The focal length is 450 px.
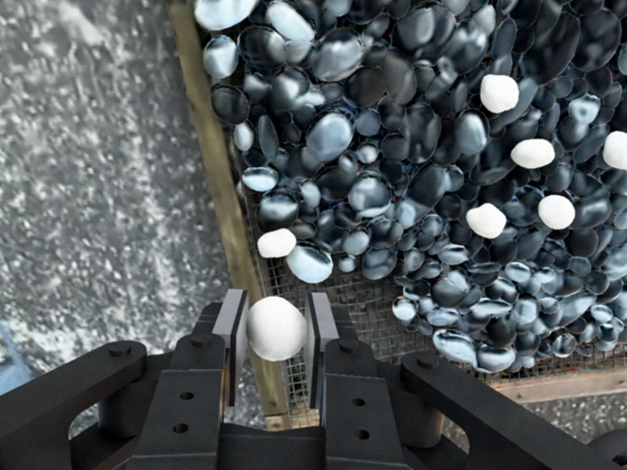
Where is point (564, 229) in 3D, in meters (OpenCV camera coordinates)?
(0.178, -0.004, 0.329)

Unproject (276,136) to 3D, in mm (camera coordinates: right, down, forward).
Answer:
(-24, -61, 281)

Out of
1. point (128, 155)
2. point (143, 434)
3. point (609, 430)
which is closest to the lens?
point (143, 434)

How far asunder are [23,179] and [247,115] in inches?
7.98

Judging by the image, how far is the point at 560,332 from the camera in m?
0.424

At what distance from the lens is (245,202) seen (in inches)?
12.06

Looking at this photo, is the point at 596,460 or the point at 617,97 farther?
the point at 617,97

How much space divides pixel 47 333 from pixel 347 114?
33.7 centimetres

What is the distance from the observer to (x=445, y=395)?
3.79 inches

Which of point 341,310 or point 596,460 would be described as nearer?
point 596,460

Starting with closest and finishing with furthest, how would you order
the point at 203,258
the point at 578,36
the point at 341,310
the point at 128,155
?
the point at 341,310, the point at 578,36, the point at 128,155, the point at 203,258

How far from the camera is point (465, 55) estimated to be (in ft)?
0.888

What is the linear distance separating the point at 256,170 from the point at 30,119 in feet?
0.601

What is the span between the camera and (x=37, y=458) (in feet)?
0.262

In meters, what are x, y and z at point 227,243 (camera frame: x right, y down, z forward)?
(-0.061, 0.006, 0.313)

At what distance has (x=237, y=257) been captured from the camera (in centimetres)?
31.7

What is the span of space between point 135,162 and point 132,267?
3.68 inches

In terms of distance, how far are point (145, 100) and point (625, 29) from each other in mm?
311

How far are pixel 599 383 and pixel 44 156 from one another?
47.9cm

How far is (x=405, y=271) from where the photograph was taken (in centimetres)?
33.8

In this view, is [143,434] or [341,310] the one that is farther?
[341,310]

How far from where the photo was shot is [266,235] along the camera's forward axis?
304 millimetres

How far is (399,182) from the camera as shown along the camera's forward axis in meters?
0.305
